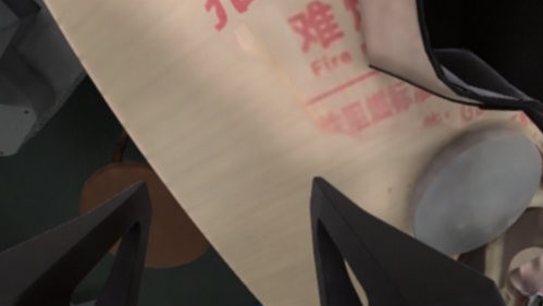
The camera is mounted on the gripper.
Operator: Operator question: how far should I jog the arm left/right and up/down to center on the grey round disc at pixel (454, 207), in m? A rough figure will do.
Robot: right 0.24 m / down 0.17 m
Operator: Does the hand have to go higher or lower in its camera image to point at point (424, 236)?
Robot: down
Operator: Estimate the distance between the fingertips and point (464, 44). Answer in m. A rough figure will do.
Robot: 0.28 m
Operator: gripper to point (424, 236): go left or go right?
Robot: right
Operator: What advance is still needed to bring the fingertips level with the grey round disc at pixel (454, 207), in m? A rough figure will do.
Robot: 0.17 m
